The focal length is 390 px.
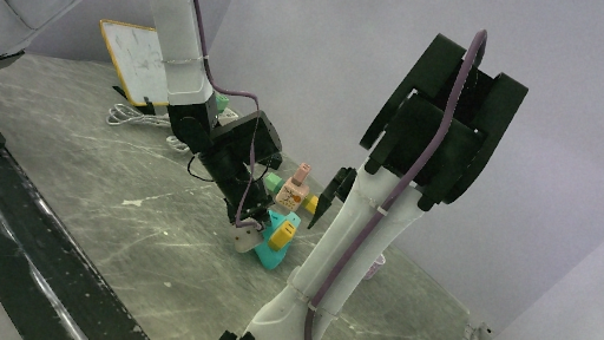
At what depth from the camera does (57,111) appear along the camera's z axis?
0.770 metres

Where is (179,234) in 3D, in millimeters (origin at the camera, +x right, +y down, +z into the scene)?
(-210, 110, 669)

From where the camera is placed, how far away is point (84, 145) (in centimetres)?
72.8

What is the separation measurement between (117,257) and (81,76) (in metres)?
0.575

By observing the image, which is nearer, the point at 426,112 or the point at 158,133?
the point at 426,112

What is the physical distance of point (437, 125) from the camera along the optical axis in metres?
0.304

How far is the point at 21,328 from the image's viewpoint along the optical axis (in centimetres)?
41.7

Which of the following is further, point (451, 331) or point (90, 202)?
point (451, 331)

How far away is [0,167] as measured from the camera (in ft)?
1.915

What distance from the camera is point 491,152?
299mm

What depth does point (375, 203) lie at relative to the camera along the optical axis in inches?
12.25

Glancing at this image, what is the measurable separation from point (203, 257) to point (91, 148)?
30.9 cm

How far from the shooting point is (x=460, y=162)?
0.298 meters

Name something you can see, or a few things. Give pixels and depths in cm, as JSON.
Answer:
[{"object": "yellow plug", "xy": [275, 241], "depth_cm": 70.2}, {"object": "pink cube socket", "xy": [290, 202], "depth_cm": 91.5}, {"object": "pink plug", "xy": [303, 169], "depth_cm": 90.1}]

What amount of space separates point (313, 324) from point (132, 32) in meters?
0.904

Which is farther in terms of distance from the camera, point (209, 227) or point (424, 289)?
point (424, 289)

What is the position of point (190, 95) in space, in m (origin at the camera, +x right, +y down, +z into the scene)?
(-0.158, -0.106, 0.552)

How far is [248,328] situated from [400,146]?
0.205 m
